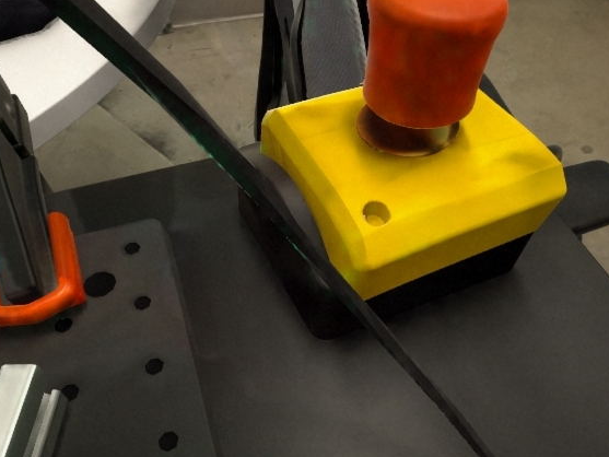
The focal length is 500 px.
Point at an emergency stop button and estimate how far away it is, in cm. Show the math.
Pixel: (435, 72)
Endpoints: (368, 41), (491, 48)
Size in the image = √((491 - 368)² + (48 - 41)²) = 123 px
True size ≈ 3.3 cm
Depth = focal length · true size / size in the image = 500 · 3.3 / 123 = 13.4 cm
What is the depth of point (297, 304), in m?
0.184
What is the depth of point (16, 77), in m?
0.428
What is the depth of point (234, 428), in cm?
16.1
